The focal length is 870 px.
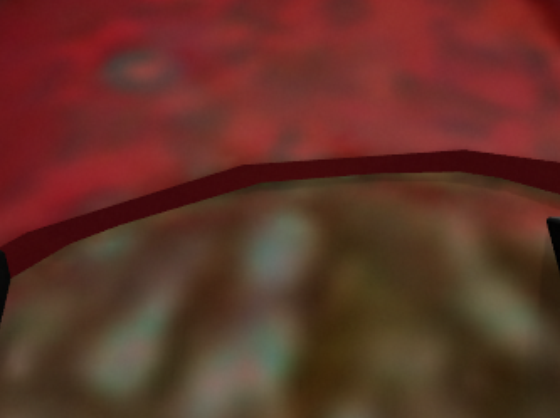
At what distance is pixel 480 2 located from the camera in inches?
3.28

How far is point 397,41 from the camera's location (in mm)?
80

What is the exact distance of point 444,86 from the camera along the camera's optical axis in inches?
2.99

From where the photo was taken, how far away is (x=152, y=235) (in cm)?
7.1

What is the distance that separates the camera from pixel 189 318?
66 mm

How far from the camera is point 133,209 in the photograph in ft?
0.235

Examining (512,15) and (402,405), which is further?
(512,15)

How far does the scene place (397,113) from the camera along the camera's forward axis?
7.4 cm

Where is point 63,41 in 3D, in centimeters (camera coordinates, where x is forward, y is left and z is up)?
(8.5, 2.1, 1.6)

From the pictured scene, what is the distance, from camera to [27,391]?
0.064m

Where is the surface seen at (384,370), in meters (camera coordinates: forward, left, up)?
(0.062, -0.007, -0.012)

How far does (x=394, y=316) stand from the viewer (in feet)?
0.212

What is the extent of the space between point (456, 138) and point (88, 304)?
0.032 m

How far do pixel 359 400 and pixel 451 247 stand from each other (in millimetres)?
15

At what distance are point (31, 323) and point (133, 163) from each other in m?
0.015

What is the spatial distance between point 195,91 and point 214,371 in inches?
1.05

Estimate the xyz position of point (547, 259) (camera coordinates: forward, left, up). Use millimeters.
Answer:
(68, -21, -4)
